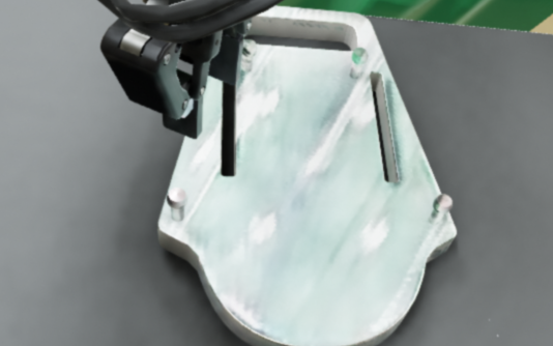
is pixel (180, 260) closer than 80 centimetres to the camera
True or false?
True
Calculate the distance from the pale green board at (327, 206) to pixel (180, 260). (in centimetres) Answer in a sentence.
The 3D distance between the pale green board at (327, 206) and pixel (180, 260) comes to 9.7 centimetres.
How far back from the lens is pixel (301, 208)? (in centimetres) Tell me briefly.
Pixel (301, 208) is at a depth of 42.7 centimetres.
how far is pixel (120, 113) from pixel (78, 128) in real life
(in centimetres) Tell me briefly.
Pixel (78, 128) and pixel (120, 113) are 3.0 centimetres apart.
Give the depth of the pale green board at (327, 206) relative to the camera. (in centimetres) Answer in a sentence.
From where the picture was taken, the pale green board at (327, 206) is about 43.0 centimetres away.
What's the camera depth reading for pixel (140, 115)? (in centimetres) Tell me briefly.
From the lens, pixel (140, 115) is about 48.4 centimetres away.
